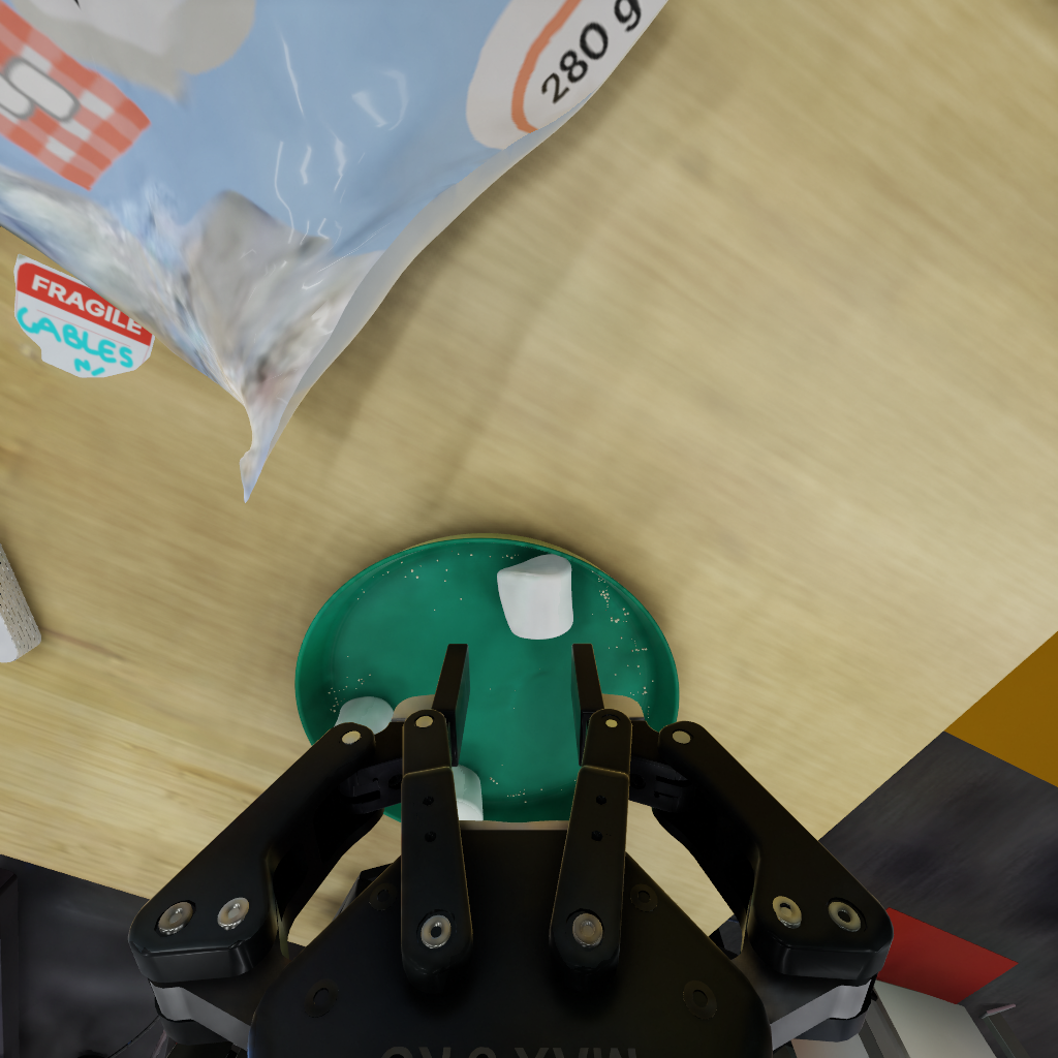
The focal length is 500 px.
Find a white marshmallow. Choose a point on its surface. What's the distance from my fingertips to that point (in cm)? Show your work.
Where the fingertips would meet: at (520, 666), depth ~ 18.5 cm
White marshmallow: at (538, 602), depth ~ 20.4 cm
Ahead = object depth - fingertip depth = 20.4 - 18.5 = 1.9 cm
Right of the fingertips ~ 0.7 cm
Down from the fingertips ~ -2.1 cm
Distance = sqrt(ahead**2 + right**2 + down**2) = sqrt(1.9**2 + 0.7**2 + (-2.1)**2) = 2.9 cm
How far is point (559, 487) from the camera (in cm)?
22.0
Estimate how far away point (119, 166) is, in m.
0.126
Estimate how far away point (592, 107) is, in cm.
16.8
